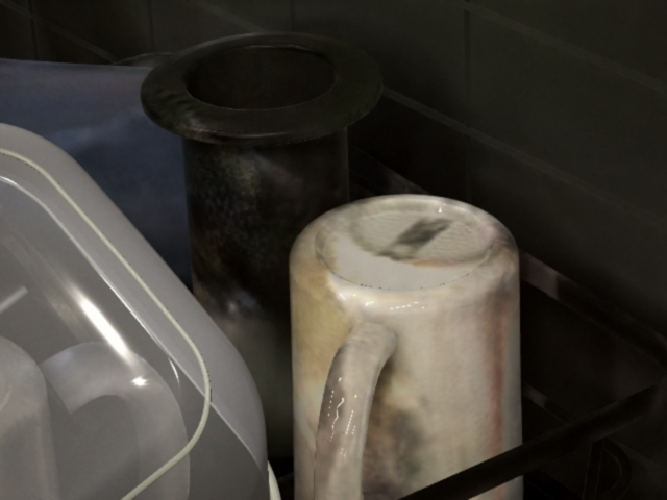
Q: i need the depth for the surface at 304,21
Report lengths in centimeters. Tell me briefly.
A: That's 80.9 cm.
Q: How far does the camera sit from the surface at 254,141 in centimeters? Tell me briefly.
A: 67.6 cm, roughly.
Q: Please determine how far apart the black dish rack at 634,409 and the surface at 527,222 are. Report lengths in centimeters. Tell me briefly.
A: It comes to 12.3 cm.
